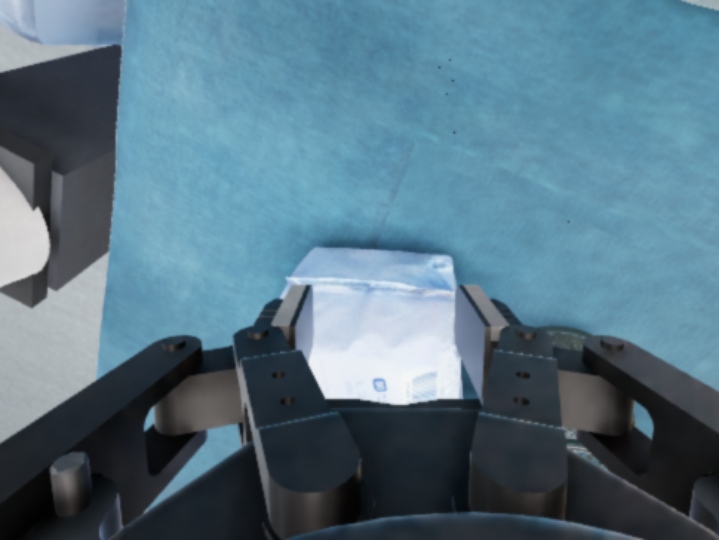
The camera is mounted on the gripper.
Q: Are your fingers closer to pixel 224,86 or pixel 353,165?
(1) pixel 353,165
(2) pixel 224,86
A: (1)
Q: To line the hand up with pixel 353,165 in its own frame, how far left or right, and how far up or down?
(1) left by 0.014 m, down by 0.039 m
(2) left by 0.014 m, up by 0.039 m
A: (2)
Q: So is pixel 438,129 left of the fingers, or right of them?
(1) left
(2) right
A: (2)
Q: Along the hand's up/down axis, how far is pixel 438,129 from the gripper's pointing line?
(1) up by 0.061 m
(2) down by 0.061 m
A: (1)
